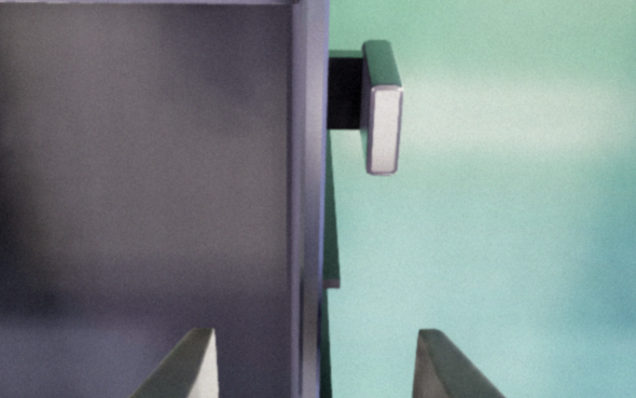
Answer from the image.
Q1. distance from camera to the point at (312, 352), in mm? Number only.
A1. 105

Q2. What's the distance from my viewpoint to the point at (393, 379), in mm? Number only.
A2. 183

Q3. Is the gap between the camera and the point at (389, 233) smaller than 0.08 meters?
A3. No.

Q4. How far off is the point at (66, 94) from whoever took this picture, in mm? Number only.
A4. 145

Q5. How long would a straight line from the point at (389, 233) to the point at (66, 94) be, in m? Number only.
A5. 0.065

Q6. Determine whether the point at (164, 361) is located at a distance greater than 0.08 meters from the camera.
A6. Yes.

